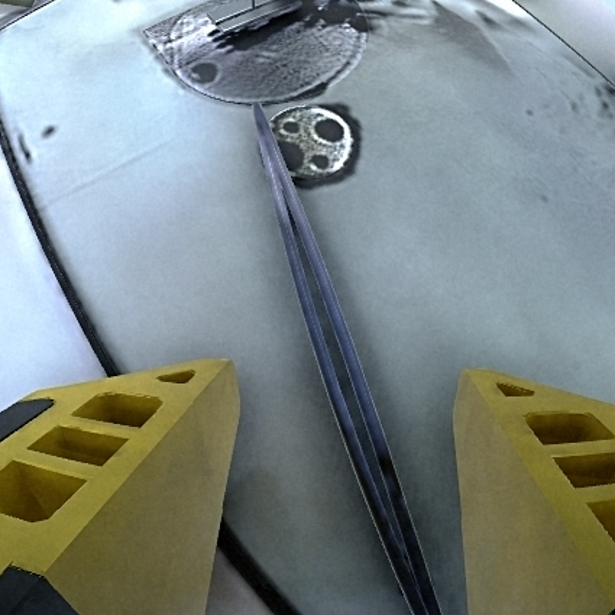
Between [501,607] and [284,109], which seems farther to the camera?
[284,109]

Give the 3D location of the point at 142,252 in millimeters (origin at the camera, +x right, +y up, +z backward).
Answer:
(-41, 13, -126)

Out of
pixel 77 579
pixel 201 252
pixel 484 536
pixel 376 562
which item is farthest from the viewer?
pixel 201 252

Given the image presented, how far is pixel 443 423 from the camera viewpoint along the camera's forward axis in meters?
0.11

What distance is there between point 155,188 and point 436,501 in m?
0.10

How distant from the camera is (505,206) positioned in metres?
0.13

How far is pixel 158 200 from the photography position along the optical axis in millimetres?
131

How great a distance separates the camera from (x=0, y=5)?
15.8 cm

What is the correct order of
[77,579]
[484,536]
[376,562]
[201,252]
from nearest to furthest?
[77,579]
[484,536]
[376,562]
[201,252]

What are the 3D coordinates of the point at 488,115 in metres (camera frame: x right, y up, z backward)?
(0.054, 0.056, -0.141)

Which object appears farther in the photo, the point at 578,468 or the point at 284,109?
the point at 284,109

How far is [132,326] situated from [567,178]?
0.408 ft

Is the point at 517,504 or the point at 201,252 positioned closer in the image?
the point at 517,504

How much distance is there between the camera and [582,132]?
0.14m

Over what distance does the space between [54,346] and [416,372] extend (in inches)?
3.40

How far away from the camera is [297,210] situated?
124 millimetres

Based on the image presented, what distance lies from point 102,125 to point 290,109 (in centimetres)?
5.6

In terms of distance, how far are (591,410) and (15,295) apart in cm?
13.0

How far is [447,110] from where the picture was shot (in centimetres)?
14.1

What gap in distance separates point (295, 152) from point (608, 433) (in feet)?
0.34

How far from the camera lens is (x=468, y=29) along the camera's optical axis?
153 mm

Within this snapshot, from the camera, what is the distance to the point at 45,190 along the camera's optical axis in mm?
131

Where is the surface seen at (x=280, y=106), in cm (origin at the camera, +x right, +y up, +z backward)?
(-0.8, 5.7, -14.1)
